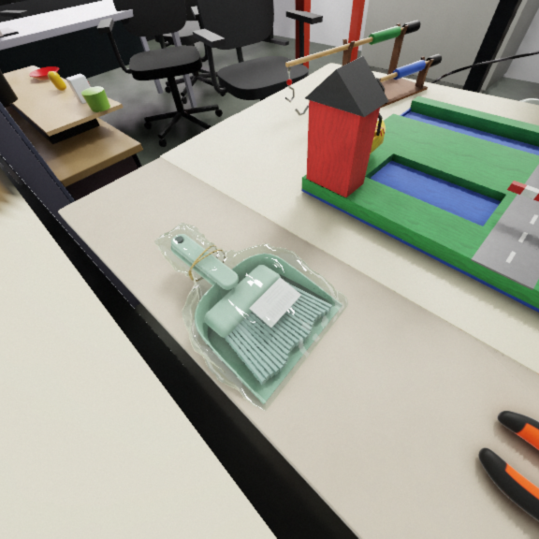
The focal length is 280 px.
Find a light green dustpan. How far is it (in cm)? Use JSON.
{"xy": [256, 343], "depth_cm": 26.9}
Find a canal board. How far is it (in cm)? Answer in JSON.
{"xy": [503, 203], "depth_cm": 36.5}
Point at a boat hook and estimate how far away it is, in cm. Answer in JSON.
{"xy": [400, 74], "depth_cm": 58.5}
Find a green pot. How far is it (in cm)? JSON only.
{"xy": [99, 101], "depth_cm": 104.5}
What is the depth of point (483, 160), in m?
0.426
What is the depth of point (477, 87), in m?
1.246
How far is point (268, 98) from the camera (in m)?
0.678
